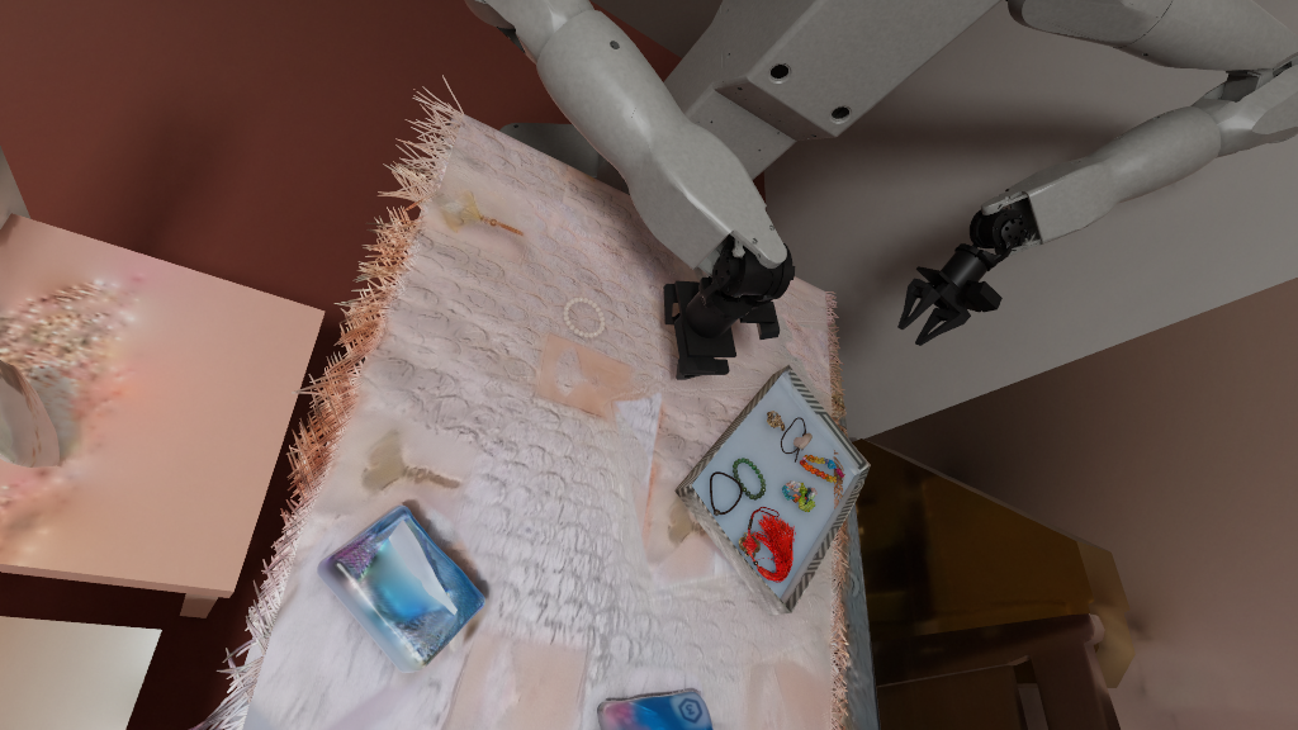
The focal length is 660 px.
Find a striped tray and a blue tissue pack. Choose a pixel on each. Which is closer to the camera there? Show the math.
Striped tray: pixel (749, 431), depth ≈ 103.9 cm
Blue tissue pack: pixel (415, 603), depth ≈ 62.0 cm
Comparison: 62.0 < 103.9
Closer to the camera: blue tissue pack
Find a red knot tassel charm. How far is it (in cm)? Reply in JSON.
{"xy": [785, 535], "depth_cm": 97.6}
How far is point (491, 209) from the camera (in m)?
0.922
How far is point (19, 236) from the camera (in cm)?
84.9
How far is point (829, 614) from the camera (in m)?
0.988
